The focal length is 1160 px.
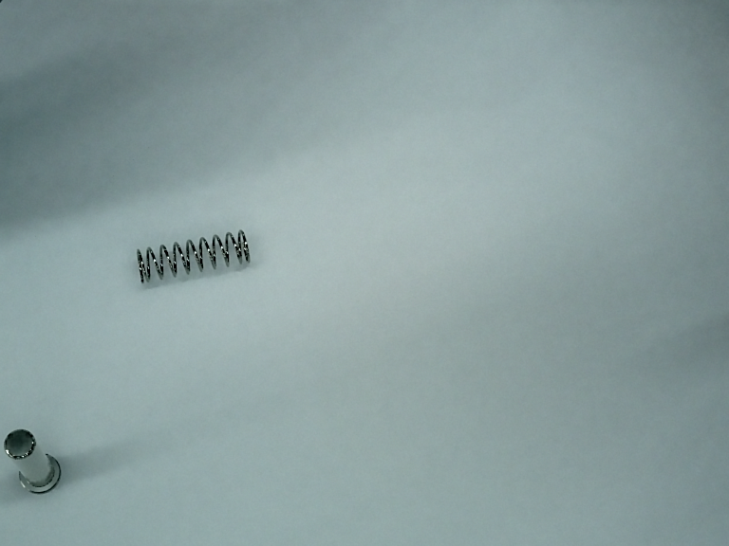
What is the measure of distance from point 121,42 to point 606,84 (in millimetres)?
246

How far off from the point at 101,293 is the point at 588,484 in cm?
23.5

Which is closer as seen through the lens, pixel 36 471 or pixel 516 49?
pixel 36 471

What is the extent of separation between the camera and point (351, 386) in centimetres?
52.0

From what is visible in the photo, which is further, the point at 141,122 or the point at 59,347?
the point at 141,122

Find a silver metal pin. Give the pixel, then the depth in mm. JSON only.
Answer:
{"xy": [32, 465], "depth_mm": 449}

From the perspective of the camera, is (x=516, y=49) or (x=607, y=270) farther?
(x=516, y=49)

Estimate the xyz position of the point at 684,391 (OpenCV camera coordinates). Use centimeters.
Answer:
(14.9, 5.5, 53.8)

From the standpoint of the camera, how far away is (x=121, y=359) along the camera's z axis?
0.51 metres

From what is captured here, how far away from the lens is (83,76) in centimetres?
56.0

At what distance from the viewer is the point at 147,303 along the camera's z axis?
1.714 feet

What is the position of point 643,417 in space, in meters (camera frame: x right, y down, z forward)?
(0.128, 0.066, 0.531)

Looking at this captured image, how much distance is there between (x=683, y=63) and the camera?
1.983 feet

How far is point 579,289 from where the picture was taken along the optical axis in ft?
1.81

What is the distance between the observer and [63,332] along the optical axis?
0.51m

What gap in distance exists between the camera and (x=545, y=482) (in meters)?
0.51

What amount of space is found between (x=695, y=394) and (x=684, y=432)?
19 mm

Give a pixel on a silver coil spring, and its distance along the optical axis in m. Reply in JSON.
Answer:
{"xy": [226, 258], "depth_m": 0.520}

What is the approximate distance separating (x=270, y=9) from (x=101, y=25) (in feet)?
0.28
